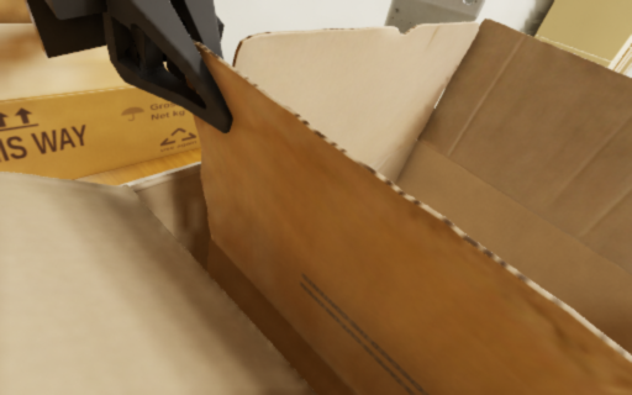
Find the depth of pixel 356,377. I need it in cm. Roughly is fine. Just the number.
22
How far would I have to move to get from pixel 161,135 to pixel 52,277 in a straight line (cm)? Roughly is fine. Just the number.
58
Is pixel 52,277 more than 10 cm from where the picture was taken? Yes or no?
Yes.
